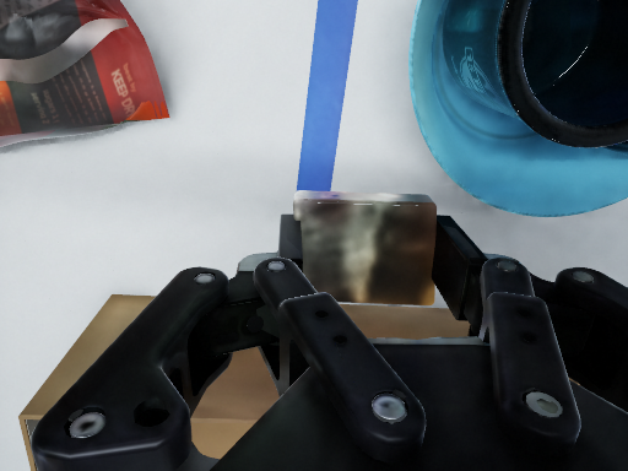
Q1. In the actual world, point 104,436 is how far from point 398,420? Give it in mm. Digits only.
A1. 45

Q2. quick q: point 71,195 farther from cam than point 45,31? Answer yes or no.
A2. yes

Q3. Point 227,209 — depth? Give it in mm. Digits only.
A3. 318

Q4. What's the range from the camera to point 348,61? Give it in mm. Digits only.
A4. 283

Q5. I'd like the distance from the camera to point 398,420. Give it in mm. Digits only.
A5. 70

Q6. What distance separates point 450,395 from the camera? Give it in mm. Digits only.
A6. 83

